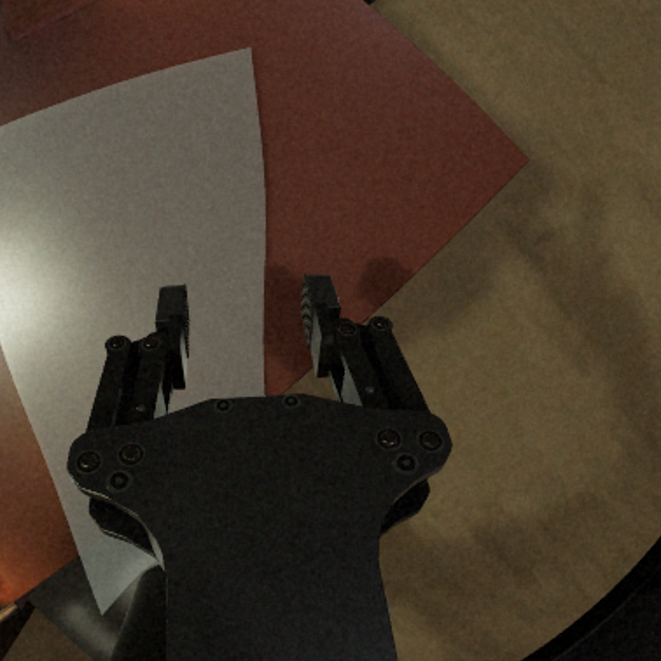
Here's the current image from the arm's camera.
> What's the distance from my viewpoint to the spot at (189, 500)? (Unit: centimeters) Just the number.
10.8
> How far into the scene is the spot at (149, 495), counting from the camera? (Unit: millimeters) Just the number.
107
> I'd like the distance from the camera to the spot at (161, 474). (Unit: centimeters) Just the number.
11.2
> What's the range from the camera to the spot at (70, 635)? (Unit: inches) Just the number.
29.2
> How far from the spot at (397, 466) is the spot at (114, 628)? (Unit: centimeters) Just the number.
86.0
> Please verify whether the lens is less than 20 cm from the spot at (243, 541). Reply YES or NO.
YES.
